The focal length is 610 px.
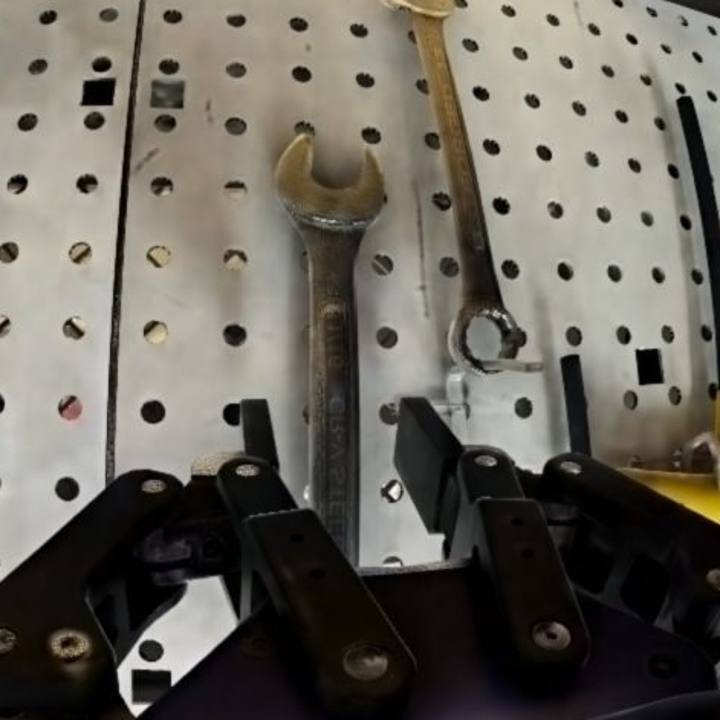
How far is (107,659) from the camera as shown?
67 mm

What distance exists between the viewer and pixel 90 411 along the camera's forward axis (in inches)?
6.85

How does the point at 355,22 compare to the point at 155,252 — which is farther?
the point at 155,252

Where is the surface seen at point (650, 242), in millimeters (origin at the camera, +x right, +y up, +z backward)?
(128, 46, -246)

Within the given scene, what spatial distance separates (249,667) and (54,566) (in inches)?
1.34

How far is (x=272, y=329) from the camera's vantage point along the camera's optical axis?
196 mm

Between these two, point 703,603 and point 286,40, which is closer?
point 703,603

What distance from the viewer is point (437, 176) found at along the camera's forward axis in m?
0.222

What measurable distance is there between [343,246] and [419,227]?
0.141 ft

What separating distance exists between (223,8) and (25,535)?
0.681 ft

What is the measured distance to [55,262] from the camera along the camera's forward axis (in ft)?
0.585

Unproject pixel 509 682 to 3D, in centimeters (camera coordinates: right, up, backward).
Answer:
(2.2, -4.3, -7.4)

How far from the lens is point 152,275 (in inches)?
7.36

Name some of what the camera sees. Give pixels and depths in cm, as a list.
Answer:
- large wrench [335, 233]: 18.6 cm
- small wrench [476, 300]: 18.5 cm

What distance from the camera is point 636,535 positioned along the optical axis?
0.362ft

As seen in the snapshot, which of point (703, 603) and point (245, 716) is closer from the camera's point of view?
point (245, 716)

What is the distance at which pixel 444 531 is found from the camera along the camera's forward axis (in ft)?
0.457

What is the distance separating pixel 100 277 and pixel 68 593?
0.128 metres
